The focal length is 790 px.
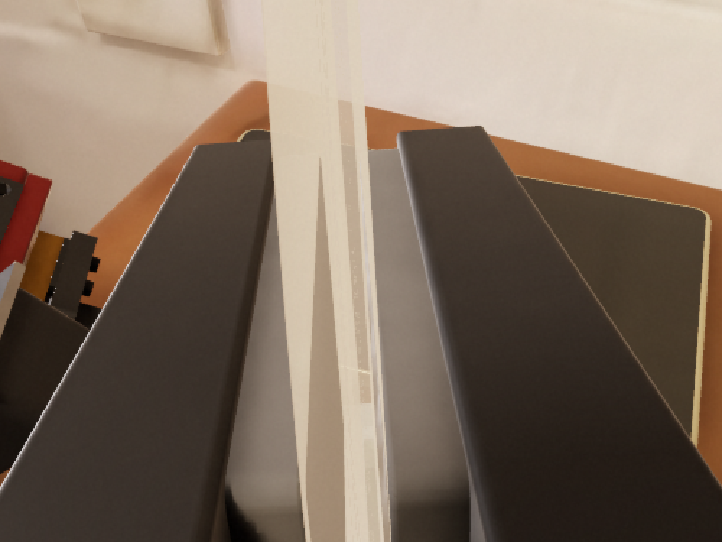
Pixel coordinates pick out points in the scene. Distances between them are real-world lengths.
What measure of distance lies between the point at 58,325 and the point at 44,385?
0.01 meters

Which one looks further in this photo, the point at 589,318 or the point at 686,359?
the point at 686,359

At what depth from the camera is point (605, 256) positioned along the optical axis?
300 mm

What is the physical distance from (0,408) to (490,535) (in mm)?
113

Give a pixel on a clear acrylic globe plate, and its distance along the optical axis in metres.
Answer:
[329, 444], 0.027 metres

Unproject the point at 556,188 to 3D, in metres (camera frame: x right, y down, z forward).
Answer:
(0.081, -0.034, 0.329)

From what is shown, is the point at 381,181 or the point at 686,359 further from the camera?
the point at 686,359

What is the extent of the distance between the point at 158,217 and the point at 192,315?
13 millimetres

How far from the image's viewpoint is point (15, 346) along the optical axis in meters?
0.13

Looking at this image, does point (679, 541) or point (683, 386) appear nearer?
point (679, 541)

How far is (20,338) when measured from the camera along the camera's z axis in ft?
0.42

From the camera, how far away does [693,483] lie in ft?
0.09

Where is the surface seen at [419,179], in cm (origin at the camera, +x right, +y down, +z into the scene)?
(0.4, -0.6, 5.1)

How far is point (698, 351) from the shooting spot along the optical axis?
26.6cm

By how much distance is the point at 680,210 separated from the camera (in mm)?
316

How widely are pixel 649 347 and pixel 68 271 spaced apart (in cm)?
18.7

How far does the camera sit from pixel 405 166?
0.179 ft

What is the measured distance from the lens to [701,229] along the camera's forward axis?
1.011 ft
